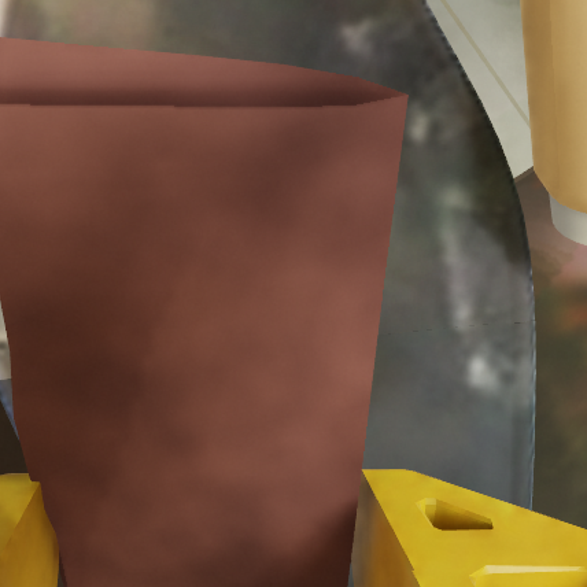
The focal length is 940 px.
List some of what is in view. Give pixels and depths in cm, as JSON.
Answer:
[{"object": "red brown sandpaper", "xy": [226, 295], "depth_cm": 7.4}]

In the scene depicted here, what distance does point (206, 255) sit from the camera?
0.072 metres

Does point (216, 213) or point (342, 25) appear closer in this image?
point (216, 213)

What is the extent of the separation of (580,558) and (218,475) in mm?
31

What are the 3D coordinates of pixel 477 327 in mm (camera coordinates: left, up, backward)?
(-25, -4, -132)

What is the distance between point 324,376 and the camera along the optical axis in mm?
79

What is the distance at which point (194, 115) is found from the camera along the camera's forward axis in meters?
0.063

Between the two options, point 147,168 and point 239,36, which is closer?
point 147,168

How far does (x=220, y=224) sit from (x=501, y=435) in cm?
7.8

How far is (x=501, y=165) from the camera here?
0.402 ft

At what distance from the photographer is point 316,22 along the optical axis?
11.1 cm

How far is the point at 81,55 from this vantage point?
6.4cm

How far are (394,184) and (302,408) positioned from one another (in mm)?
23

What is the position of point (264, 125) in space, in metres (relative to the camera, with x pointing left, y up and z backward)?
(0.002, 0.011, -0.063)

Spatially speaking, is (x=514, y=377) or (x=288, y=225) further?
(x=514, y=377)

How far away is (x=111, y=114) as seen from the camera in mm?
64

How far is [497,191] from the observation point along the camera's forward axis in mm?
124
